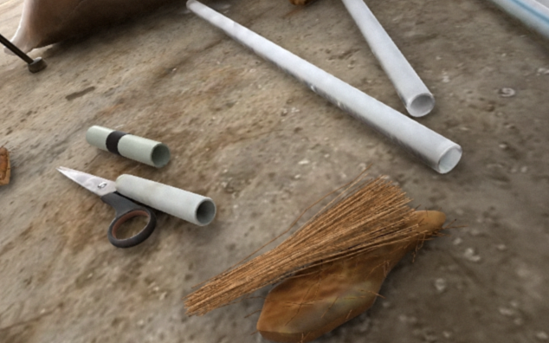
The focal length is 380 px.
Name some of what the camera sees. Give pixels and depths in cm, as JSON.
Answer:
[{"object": "short grey tube", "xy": [115, 142], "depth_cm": 28.6}, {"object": "white pipe", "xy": [399, 76], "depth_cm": 24.8}]

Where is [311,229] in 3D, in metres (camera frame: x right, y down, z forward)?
(0.016, 0.025, 0.164)

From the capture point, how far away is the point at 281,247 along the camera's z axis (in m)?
0.17

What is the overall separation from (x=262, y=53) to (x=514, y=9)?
19.7cm

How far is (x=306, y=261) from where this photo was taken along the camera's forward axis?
0.522 ft

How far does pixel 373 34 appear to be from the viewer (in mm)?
300

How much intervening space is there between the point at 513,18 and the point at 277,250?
25.6cm

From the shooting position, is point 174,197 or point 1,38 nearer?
point 174,197

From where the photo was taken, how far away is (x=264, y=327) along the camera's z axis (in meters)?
0.15

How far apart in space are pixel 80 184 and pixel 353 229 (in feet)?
0.70

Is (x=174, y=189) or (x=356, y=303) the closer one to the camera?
(x=356, y=303)

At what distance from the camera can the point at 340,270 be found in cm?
15.9

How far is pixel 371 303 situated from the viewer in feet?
0.50

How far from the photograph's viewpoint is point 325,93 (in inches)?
10.51

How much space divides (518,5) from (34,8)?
1.920ft

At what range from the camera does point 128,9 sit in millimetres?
572

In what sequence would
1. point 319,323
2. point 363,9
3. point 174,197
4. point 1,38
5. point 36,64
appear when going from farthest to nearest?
point 36,64, point 1,38, point 363,9, point 174,197, point 319,323

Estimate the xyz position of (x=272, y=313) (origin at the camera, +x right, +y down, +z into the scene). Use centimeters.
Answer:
(-0.1, 5.7, 15.3)
